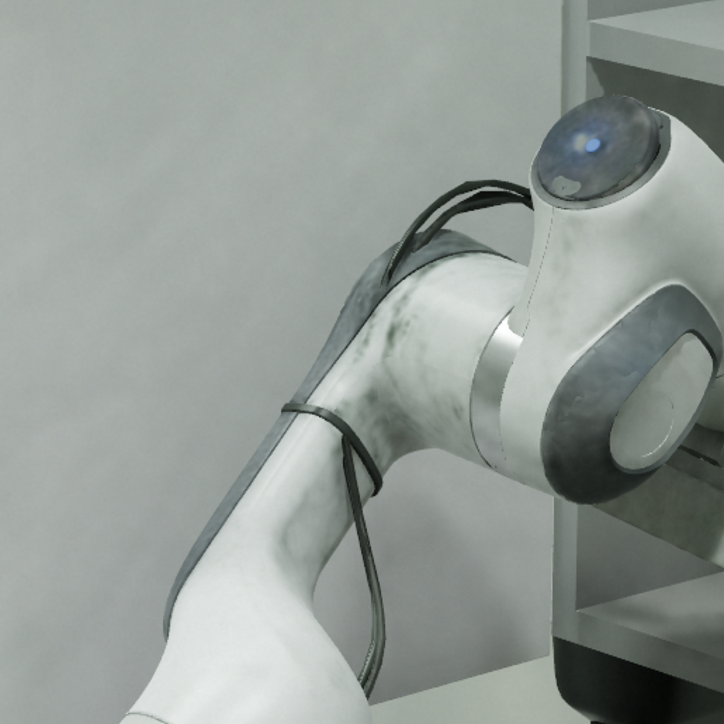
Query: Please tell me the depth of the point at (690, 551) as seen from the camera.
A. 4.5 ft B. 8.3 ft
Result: B. 8.3 ft
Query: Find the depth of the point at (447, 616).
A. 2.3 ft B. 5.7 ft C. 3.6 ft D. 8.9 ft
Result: D. 8.9 ft
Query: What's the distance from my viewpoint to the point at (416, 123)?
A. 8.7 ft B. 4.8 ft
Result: A. 8.7 ft
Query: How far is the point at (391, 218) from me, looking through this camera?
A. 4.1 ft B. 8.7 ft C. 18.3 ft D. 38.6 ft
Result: B. 8.7 ft
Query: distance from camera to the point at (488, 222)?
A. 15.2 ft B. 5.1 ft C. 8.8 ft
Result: C. 8.8 ft
